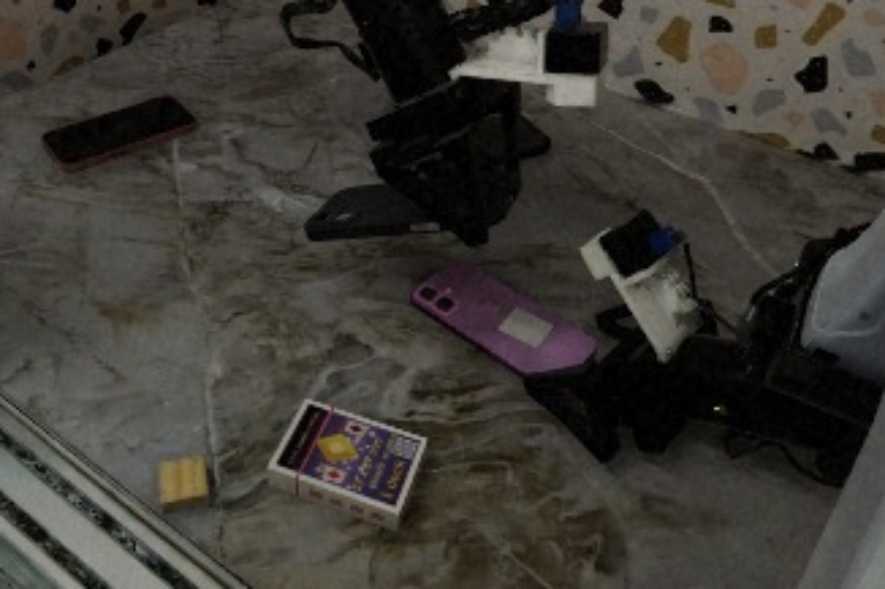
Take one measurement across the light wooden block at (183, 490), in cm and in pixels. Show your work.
Actual size ≈ 3.2 cm
Opposite edges: (179, 458), (186, 509)
Size in the image = √((186 - 179)² + (509 - 458)²) = 51 px
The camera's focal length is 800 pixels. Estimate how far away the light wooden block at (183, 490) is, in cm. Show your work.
Depth = focal length × actual size / size in the image = 800 × 3.2 / 51 = 50.2 cm
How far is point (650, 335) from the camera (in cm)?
51.6
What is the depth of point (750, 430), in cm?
49.2
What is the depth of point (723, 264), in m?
0.729
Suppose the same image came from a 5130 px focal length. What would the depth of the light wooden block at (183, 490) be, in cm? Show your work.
Depth = focal length × actual size / size in the image = 5130 × 3.2 / 51 = 321.9 cm
